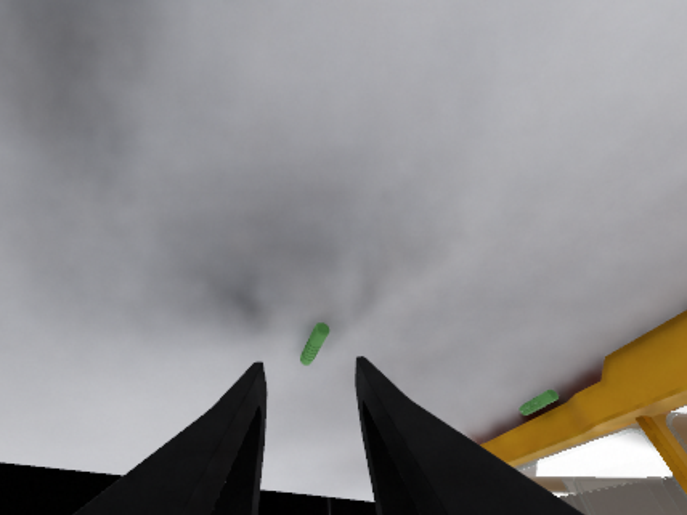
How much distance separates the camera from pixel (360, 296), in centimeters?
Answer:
10.9
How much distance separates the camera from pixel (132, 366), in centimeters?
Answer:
12.5
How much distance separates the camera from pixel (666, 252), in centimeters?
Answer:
11.1
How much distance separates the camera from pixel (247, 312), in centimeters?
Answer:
10.8
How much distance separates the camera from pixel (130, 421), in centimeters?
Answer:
16.5
